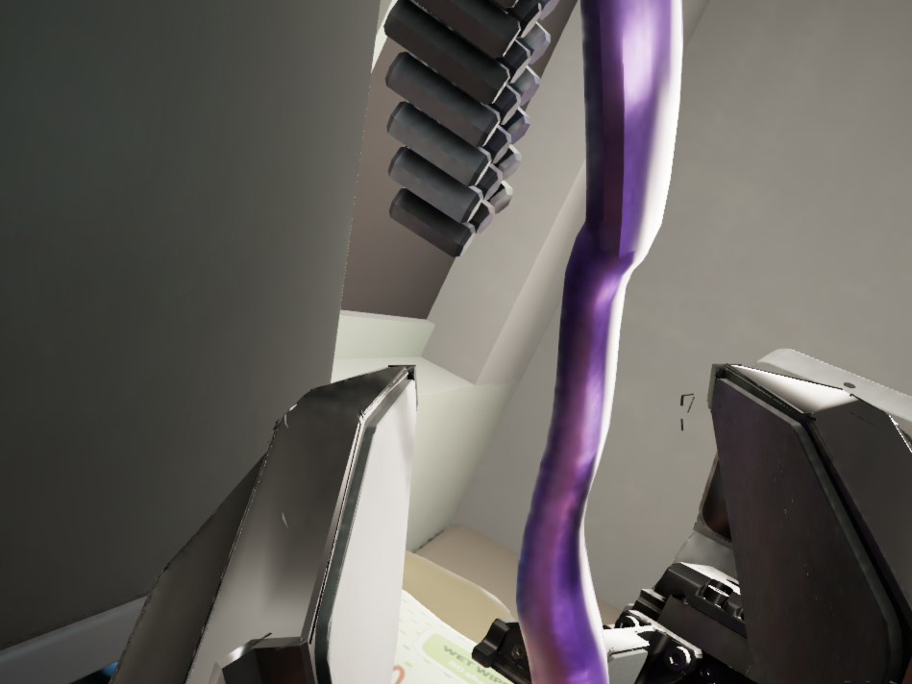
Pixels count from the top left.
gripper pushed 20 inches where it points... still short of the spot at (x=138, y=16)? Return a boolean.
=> false
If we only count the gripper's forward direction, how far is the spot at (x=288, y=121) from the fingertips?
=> It's 27.3 centimetres.
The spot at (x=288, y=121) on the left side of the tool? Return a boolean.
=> true
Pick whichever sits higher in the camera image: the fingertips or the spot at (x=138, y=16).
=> The spot at (x=138, y=16) is higher in the camera image.
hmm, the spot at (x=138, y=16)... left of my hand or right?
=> Easy: left.
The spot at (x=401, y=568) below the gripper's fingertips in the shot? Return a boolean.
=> True.
